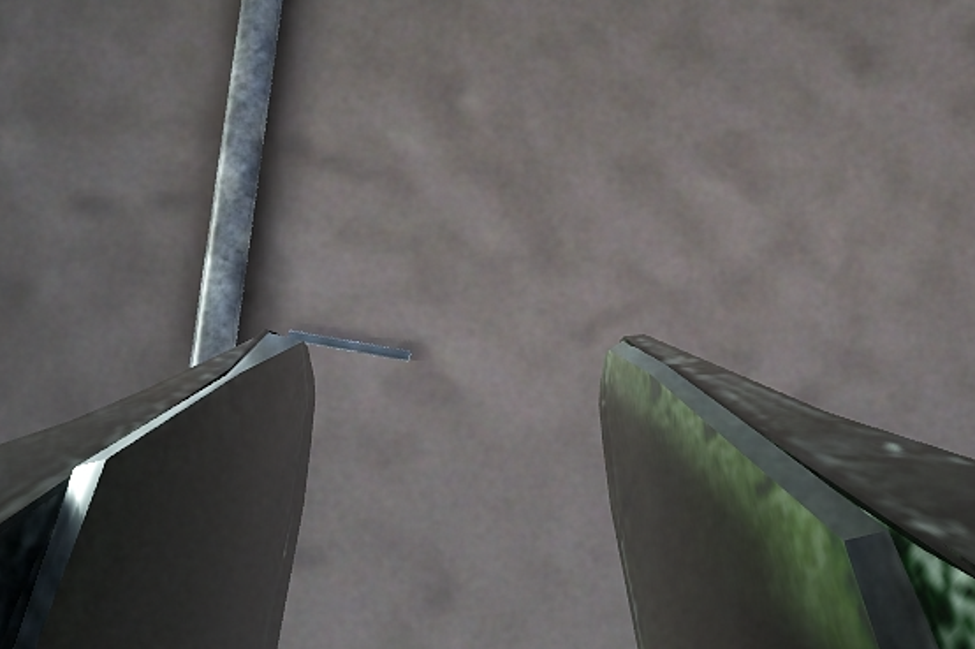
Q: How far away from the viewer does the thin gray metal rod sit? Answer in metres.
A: 0.199
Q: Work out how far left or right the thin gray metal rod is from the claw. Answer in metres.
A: 0.048 to the left
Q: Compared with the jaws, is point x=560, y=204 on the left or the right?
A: right
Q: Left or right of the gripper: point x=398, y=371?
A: left
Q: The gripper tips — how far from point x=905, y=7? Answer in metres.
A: 0.183
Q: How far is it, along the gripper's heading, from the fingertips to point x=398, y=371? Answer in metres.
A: 0.060
